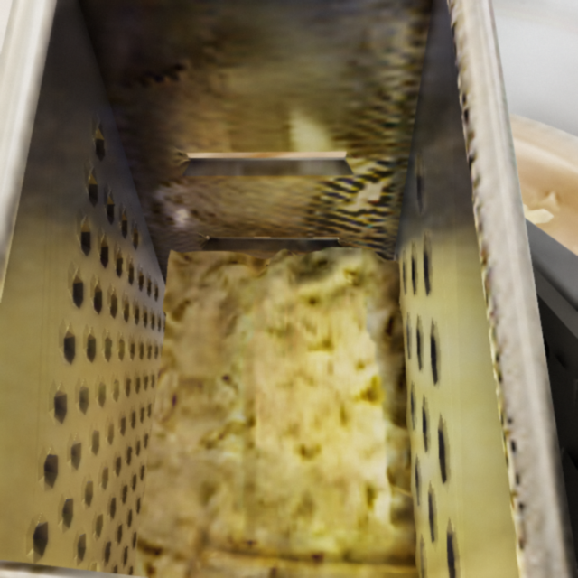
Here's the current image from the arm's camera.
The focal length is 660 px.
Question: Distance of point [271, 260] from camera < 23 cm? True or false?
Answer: true

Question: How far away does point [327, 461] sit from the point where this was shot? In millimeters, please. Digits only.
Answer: 105

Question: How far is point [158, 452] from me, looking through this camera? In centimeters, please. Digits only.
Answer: 10.6

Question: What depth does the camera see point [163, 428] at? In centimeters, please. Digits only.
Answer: 10.8

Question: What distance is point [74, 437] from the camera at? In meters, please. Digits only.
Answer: 0.075

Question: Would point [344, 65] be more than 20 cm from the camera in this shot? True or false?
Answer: false

